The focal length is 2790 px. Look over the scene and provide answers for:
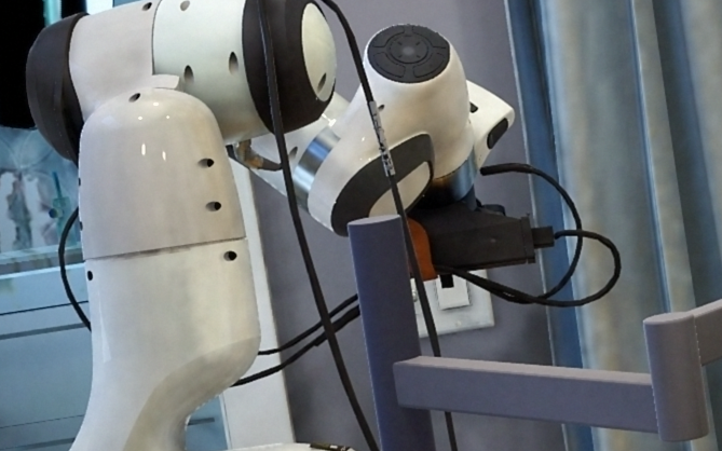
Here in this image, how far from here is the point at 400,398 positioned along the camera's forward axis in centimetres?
152.1

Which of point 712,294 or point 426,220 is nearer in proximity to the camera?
point 426,220

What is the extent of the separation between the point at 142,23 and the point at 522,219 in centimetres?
57.2

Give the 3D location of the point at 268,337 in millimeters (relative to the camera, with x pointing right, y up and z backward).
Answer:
(-89, -107, -2678)

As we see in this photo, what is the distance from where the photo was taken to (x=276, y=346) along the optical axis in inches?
105.41

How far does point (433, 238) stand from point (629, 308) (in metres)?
0.247

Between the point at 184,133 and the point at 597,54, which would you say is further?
the point at 597,54

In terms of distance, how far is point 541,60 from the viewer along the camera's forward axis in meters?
2.621

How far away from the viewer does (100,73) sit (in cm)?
191.5

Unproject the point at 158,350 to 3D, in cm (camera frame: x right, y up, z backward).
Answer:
(-13.2, -8.1, -182.8)

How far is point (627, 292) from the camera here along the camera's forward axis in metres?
2.548

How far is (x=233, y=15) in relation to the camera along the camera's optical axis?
1908mm

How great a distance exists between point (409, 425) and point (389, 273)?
0.085 m

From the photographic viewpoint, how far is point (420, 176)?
2318 millimetres

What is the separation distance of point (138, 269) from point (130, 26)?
0.192 m

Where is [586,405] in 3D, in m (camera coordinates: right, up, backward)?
(0.112, -0.089, -1.386)

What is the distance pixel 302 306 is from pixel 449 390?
3.968 feet

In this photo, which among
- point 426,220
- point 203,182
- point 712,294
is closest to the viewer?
point 203,182

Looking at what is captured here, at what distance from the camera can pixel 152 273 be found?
1827 mm

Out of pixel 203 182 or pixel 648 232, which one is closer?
pixel 203 182

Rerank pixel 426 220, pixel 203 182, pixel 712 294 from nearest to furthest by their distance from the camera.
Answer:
1. pixel 203 182
2. pixel 426 220
3. pixel 712 294

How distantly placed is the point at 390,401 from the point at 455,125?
32.83 inches

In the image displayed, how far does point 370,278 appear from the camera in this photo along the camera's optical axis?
1.518 meters
